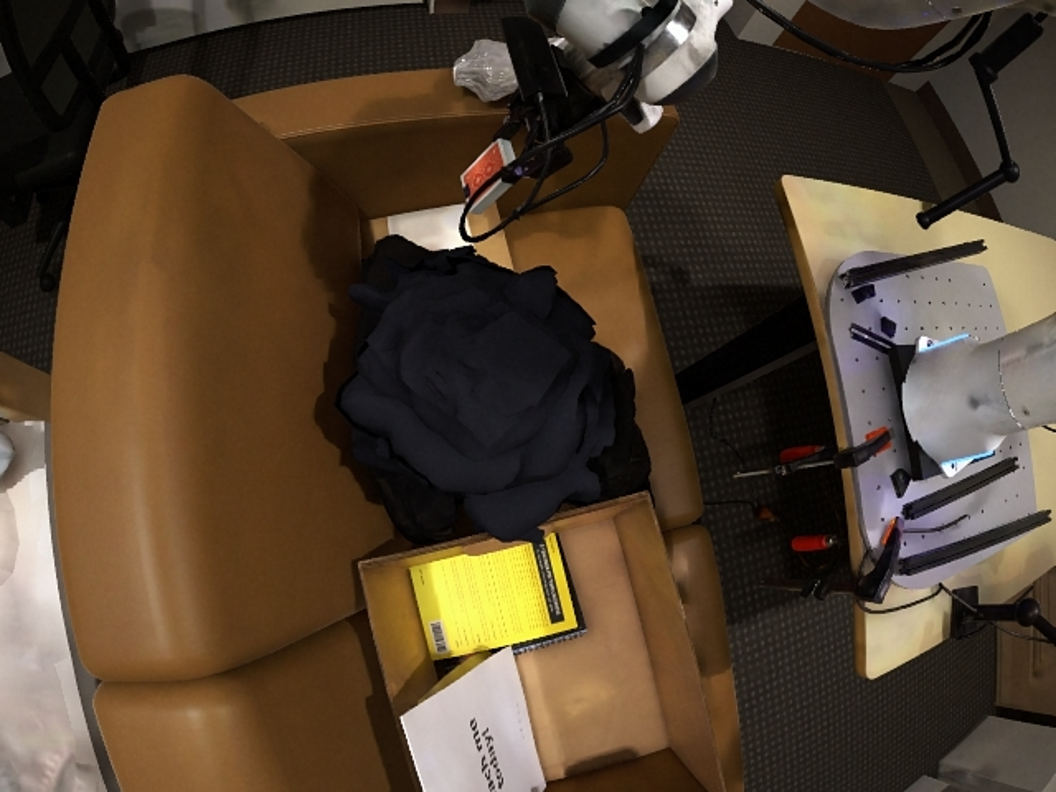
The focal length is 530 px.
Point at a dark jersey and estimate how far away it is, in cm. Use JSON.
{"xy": [510, 411], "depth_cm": 43.3}
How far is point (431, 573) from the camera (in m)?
0.703
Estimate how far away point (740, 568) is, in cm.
128.1
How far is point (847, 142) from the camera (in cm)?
180.4
